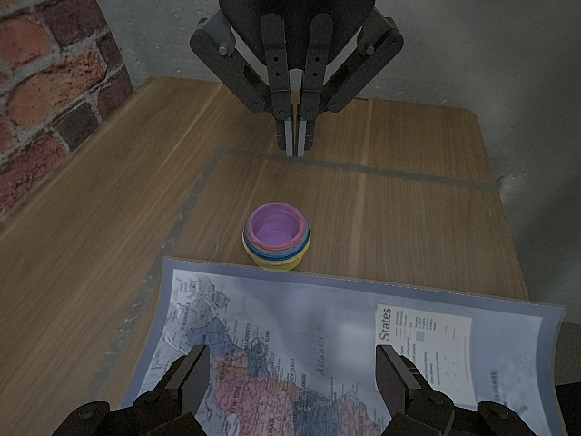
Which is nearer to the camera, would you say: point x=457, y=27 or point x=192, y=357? point x=192, y=357
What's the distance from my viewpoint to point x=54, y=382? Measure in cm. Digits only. 30.4
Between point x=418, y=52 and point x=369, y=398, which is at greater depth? point x=418, y=52
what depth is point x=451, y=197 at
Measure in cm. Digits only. 45.7
